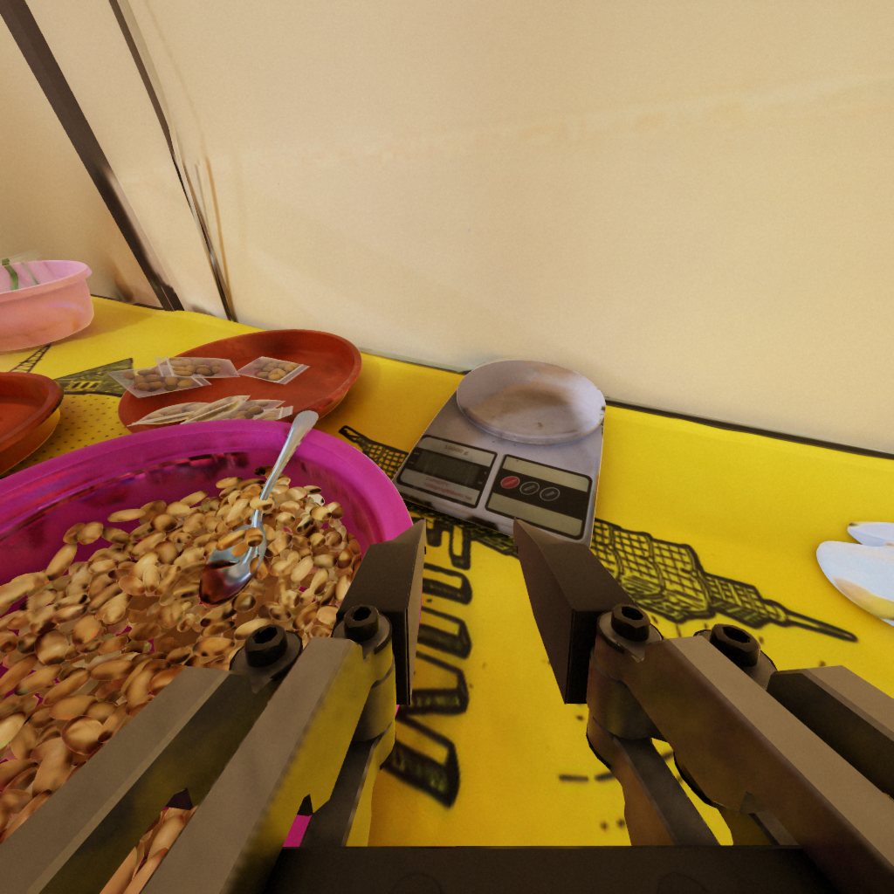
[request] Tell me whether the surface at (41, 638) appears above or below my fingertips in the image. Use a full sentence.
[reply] The surface at (41, 638) appears below the fingertips in the image.
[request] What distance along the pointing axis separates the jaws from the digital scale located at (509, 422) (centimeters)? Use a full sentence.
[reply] Only counting the approach direction, the digital scale located at (509, 422) is forward of the fingertip plane by 19.0 cm.
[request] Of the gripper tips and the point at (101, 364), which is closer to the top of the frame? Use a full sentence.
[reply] The point at (101, 364) is closer to the top edge than the gripper tips.
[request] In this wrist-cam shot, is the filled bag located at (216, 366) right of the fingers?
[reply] No.
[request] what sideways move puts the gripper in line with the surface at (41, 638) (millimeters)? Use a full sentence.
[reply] The horizontal offset in the image from the tool tip to the surface at (41, 638) is 213 mm to the left.
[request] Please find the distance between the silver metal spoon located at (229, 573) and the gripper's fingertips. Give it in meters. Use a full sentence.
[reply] The gap between the jaw tips and the silver metal spoon located at (229, 573) is about 0.144 m.
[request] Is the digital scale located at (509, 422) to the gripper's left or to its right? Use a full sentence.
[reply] The digital scale located at (509, 422) lies to the gripper's right.
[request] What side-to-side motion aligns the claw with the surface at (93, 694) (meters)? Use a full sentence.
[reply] With respect to the gripper tips, the lateral displacement of the surface at (93, 694) is 0.183 m to the left.
